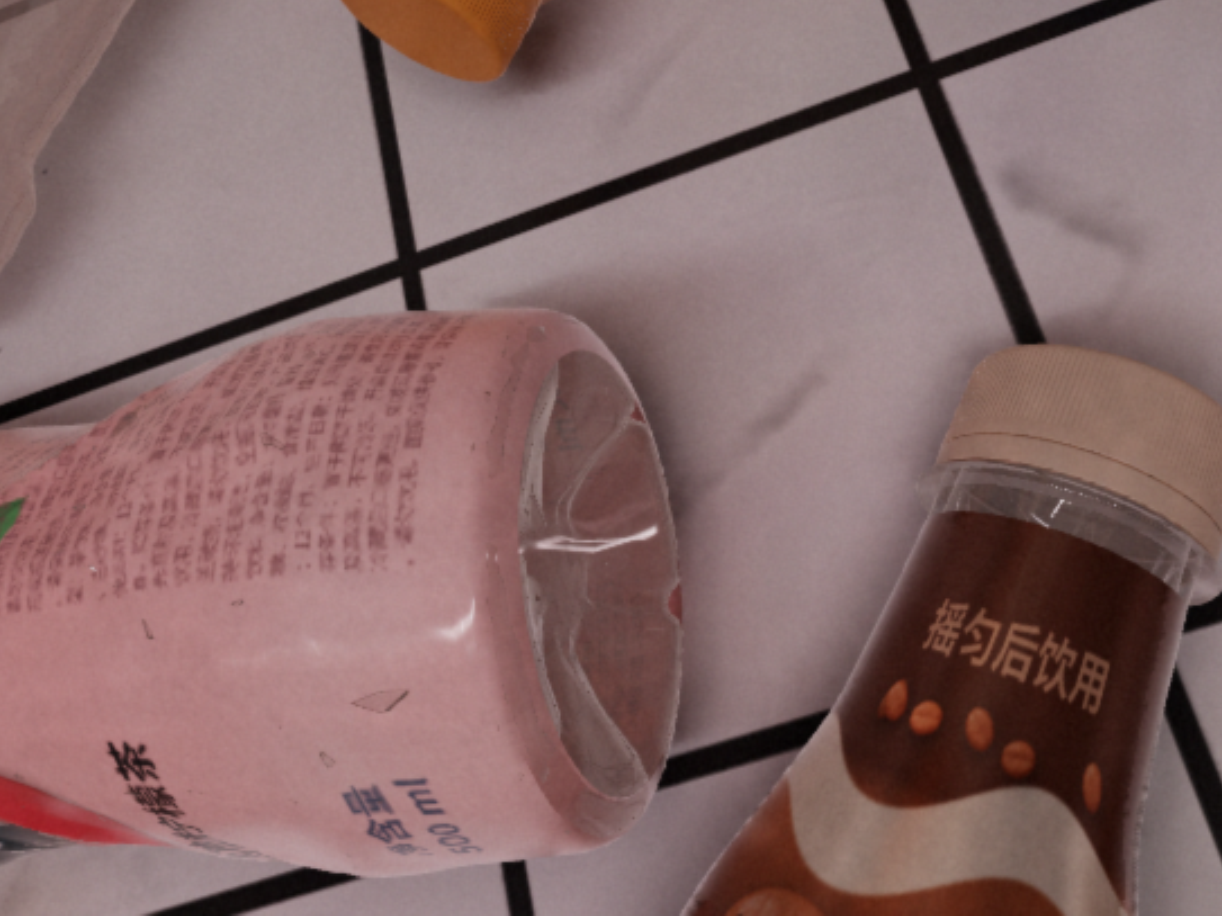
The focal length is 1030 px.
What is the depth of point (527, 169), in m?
0.193
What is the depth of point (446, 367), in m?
0.110
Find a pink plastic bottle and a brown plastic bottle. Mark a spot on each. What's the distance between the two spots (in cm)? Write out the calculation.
Pink plastic bottle: pixel (498, 514), depth ≈ 10.2 cm
Brown plastic bottle: pixel (944, 795), depth ≈ 10.5 cm
Difference across the image ≈ 5.3 cm
Depth difference = 10.5 - 10.2 = 0.3 cm
Distance = √(difference across the image² + depth difference²) = √(5.3² + 0.3²) = 5.3 cm
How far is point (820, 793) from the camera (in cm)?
11.1
